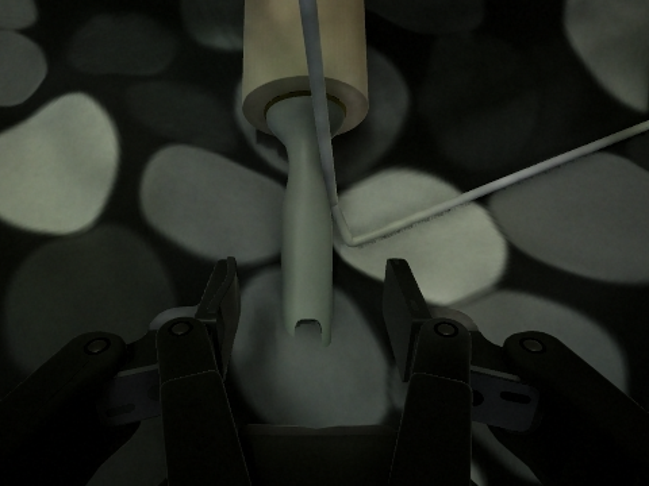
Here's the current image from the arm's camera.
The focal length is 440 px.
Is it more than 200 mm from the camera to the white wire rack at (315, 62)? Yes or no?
no

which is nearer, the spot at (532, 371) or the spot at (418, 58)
spot at (532, 371)

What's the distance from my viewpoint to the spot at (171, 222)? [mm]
192

